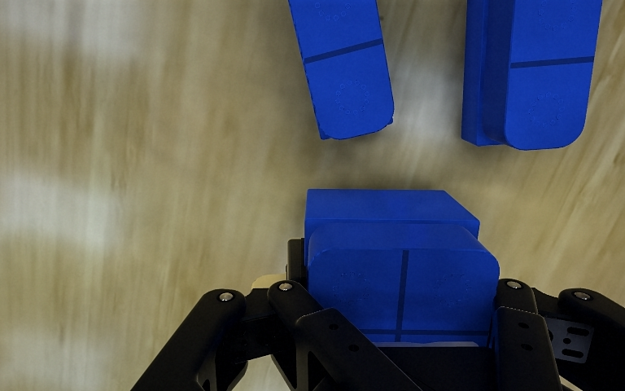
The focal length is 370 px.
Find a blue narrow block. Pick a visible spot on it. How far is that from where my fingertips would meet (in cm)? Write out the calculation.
Where the fingertips would meet: pixel (372, 255), depth ≈ 17.2 cm
Blue narrow block: pixel (328, 38), depth ≈ 12.5 cm
Ahead = object depth − fingertip depth = 12.5 − 17.2 = -4.7 cm
Right of the fingertips ≈ -2.3 cm
Down from the fingertips ≈ -8.1 cm
Distance = √(ahead² + right² + down²) = √((-4.7)² + (-2.3)² + (-8.1)²) = 9.6 cm
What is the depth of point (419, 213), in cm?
13.7
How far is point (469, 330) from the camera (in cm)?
12.0
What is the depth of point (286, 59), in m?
0.166
